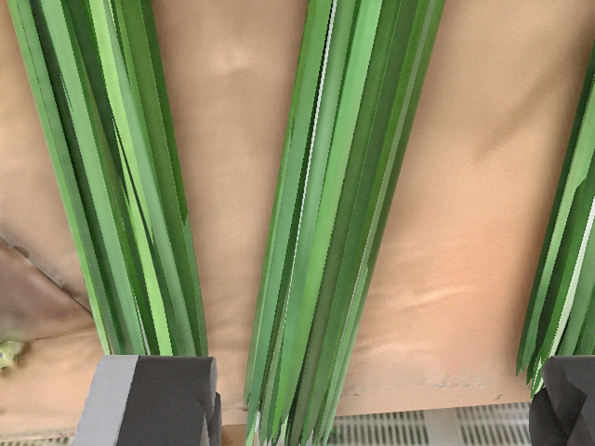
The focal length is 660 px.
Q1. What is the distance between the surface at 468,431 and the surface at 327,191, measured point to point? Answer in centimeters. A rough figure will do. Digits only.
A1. 93

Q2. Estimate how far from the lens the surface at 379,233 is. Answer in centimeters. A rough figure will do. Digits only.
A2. 23

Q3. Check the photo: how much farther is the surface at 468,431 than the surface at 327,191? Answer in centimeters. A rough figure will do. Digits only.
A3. 83

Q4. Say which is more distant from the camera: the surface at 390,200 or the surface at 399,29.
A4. surface at 390,200

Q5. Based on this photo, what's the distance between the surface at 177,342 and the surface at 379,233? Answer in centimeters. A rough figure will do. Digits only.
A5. 9

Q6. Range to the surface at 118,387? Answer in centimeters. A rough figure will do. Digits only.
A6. 8

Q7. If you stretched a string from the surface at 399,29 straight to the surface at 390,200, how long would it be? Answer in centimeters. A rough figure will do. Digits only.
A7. 6

